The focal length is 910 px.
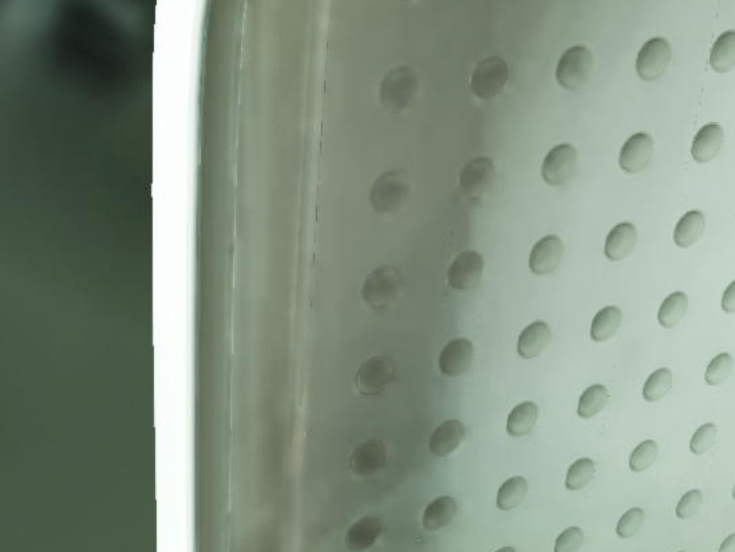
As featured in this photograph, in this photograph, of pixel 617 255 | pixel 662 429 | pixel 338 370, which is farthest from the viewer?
pixel 662 429

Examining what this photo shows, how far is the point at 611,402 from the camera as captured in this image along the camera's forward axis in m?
0.189

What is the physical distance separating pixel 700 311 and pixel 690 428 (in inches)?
1.07

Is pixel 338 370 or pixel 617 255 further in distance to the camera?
pixel 617 255

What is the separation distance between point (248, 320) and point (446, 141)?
4.1cm

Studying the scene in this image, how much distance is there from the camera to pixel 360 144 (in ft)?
0.446

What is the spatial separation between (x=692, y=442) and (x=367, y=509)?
80 millimetres

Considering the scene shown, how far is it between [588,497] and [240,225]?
0.335 feet

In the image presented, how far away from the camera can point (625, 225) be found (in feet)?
0.568

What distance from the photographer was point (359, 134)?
13.5 centimetres

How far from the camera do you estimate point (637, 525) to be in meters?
0.209

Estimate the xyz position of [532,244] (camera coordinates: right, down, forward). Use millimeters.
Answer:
(26, -6, 162)

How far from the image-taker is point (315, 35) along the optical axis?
0.126m

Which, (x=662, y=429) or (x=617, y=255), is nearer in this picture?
(x=617, y=255)

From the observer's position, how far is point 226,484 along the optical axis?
0.097 metres

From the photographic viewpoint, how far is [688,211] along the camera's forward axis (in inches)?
7.05

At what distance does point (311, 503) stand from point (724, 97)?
0.328ft

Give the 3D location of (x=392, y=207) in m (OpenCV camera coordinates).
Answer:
(0.003, -0.011, 0.144)

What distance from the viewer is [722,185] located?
7.13 inches

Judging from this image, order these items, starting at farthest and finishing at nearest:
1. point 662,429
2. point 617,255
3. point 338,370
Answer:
point 662,429 > point 617,255 > point 338,370

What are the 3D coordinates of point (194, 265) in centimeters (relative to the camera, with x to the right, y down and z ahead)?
(-1.4, -0.1, 7.3)
